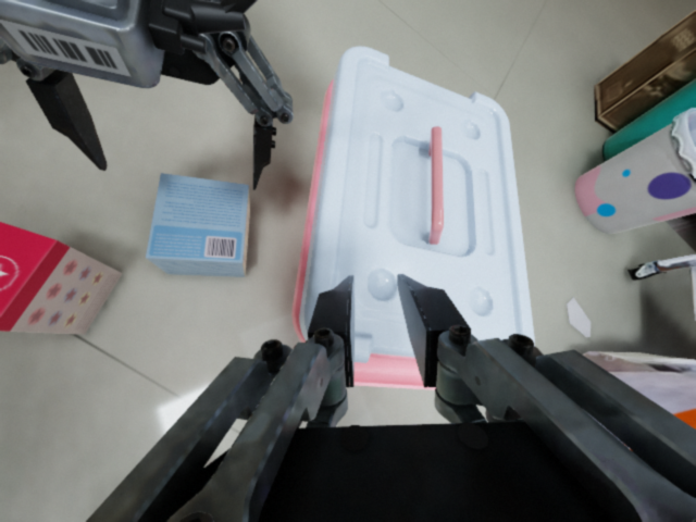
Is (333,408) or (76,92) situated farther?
(76,92)

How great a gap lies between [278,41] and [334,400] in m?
0.575

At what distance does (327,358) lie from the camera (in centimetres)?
6.6

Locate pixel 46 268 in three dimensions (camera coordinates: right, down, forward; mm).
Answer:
(-224, 5, 203)

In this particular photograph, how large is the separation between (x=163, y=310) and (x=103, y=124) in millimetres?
248

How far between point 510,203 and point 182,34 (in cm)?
26.8

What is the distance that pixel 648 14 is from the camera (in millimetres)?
1082

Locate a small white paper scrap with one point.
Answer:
(572, 307)

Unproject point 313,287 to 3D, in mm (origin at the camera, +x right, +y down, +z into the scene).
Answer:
(-22, 17, 178)

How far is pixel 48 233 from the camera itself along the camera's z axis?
0.292 metres

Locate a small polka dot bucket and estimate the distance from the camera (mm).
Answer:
[609,200], 544 mm

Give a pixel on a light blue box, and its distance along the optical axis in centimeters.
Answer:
(200,231), 27.4 centimeters

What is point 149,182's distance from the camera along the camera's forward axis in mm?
337

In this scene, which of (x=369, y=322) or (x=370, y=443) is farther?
(x=369, y=322)

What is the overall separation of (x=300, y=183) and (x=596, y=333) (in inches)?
23.51

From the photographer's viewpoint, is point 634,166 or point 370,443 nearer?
point 370,443

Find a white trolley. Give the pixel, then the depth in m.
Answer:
(647, 270), 0.549 m

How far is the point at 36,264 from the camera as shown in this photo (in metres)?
0.195

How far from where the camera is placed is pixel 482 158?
10.50 inches

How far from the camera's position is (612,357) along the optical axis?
1.339 feet

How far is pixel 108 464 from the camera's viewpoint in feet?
0.846
